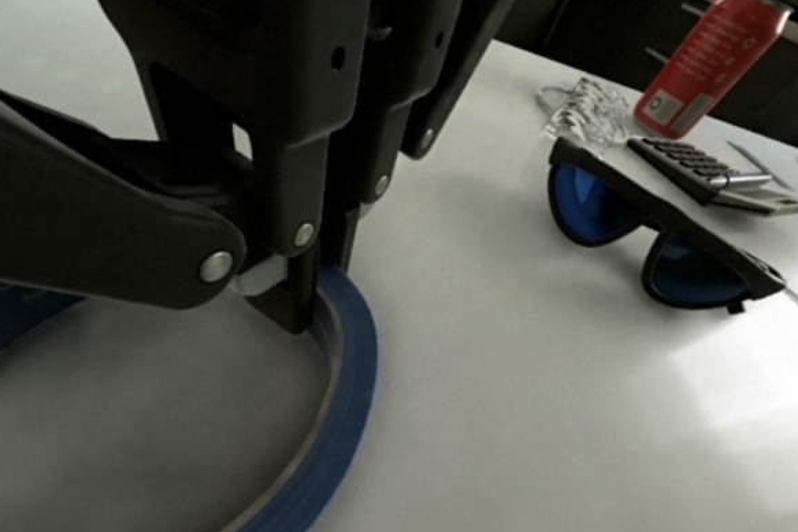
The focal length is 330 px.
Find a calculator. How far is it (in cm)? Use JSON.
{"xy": [696, 175], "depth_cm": 28.9}
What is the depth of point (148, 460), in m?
0.08
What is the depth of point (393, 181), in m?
0.17
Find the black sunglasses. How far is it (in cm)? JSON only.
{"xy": [579, 212], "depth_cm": 18.2}
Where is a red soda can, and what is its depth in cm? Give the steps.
Pixel: (722, 28)
Edges: (689, 34), (737, 79)
Apparent size = sqrt((737 - 689)^2 + (79 - 34)^2) = 66 px
True size: about 6.4 cm
Distance = focal length * true size / apparent size = 330 * 6.4 / 66 = 32.0 cm
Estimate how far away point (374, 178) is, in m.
0.07
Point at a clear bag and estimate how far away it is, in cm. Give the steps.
Pixel: (586, 116)
Edges: (562, 104), (614, 133)
Apparent size = sqrt((614 - 562)^2 + (133 - 104)^2) = 60 px
True size: about 5.4 cm
Distance = focal length * true size / apparent size = 330 * 5.4 / 60 = 29.7 cm
